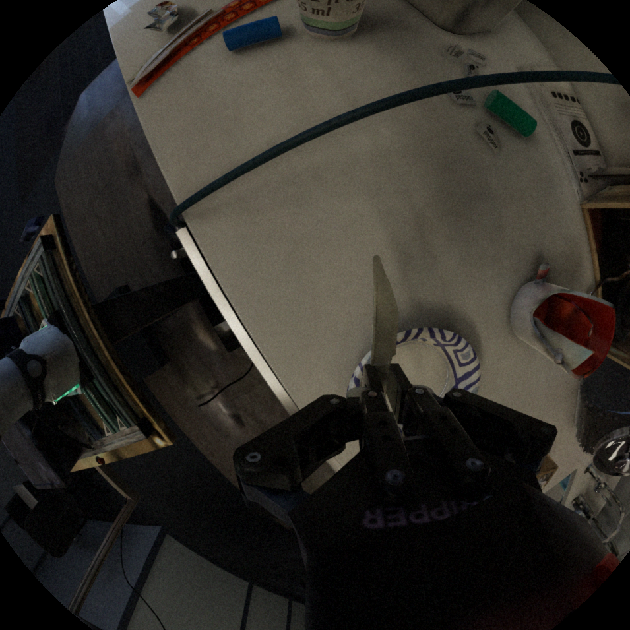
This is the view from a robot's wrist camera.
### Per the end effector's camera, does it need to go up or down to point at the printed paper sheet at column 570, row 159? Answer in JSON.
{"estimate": "up"}

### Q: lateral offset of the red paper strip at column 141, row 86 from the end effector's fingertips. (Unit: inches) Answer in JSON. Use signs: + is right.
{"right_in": -10.4}

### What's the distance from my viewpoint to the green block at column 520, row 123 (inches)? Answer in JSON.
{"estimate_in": 6.7}

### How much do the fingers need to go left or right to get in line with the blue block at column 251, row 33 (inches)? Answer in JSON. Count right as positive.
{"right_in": -4.4}

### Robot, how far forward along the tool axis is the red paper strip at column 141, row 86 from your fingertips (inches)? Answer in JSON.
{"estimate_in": 3.1}

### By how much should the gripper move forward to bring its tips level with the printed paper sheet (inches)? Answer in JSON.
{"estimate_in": 3.8}

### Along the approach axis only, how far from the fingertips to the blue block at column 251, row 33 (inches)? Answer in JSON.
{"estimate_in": 2.3}

